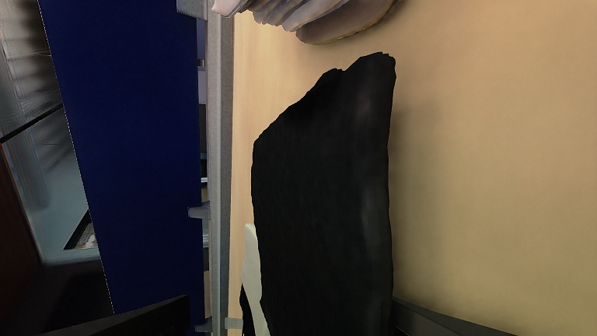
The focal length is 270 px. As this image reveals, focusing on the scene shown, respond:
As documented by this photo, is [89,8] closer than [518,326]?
No

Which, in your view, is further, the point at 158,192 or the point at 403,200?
the point at 158,192

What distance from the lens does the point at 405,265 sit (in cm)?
12.1

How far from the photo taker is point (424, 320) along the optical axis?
8.5 centimetres

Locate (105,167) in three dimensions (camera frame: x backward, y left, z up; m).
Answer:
(-0.728, 0.530, 0.001)

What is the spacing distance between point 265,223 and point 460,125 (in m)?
0.146

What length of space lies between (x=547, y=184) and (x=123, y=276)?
3.652 ft

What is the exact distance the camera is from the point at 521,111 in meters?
0.075

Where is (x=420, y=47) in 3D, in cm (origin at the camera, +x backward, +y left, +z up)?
(-10.9, -5.0, 5.0)

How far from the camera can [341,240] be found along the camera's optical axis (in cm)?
10.0

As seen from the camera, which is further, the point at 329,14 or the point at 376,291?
the point at 329,14

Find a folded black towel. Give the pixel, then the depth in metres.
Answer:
[347, 270], 0.096 metres

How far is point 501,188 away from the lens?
0.081m

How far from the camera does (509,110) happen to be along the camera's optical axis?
0.078 meters

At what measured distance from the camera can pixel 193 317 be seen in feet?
3.588

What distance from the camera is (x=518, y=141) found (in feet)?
0.250

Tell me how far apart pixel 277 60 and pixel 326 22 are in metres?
0.145

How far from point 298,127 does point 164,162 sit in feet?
2.475
